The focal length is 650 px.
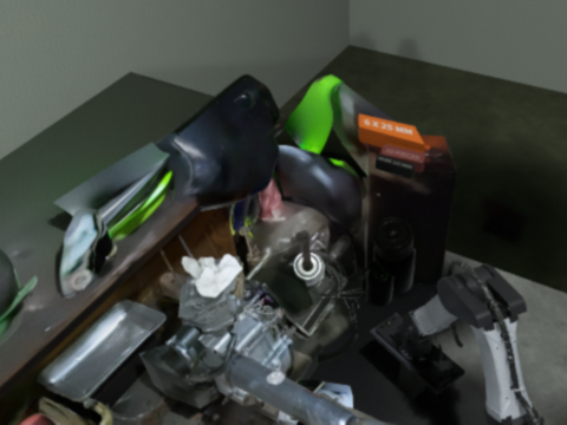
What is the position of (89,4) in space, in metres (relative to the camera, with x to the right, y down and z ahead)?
(-0.474, -0.508, 1.579)

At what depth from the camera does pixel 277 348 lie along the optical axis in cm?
143.1

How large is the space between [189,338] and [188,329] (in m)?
0.020

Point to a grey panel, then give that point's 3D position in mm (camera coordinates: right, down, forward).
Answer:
(131, 171), at (-294, -79, 1256)

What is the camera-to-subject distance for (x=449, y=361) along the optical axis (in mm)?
1426

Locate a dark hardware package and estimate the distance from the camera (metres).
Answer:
(408, 170), 1.525 metres

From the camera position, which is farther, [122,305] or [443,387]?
[122,305]

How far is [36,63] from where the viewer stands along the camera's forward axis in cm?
150.1

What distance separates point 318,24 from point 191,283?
5.074ft

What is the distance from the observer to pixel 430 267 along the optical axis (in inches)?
69.55

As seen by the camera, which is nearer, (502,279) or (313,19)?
(502,279)

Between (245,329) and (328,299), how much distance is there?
0.969ft

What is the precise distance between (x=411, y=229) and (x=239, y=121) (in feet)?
1.758

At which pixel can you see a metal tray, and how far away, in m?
(71, 373), 1.504 m

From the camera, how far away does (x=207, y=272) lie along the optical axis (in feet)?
4.461

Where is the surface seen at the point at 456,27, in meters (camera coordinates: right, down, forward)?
(0.679, -0.725, 2.568)

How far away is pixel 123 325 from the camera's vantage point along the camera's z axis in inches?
63.03

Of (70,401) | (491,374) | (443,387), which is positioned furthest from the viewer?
(70,401)

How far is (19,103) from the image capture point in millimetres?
1497

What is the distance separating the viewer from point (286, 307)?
1.590 m

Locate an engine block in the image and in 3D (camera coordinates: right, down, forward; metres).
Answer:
(256, 332), at (-0.056, 0.253, 1.371)

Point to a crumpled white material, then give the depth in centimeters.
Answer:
(210,287), 133.1 centimeters
